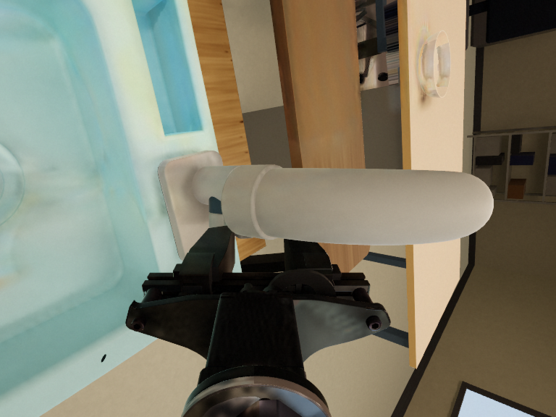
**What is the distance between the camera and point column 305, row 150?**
It's about 310 mm away.

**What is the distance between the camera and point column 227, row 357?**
It's about 88 mm away.

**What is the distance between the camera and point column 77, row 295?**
It's about 224 mm away.

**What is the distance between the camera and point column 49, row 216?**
It's about 207 mm away.

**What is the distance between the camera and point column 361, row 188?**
It's about 70 mm away.

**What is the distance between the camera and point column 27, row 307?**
It's about 201 mm away.

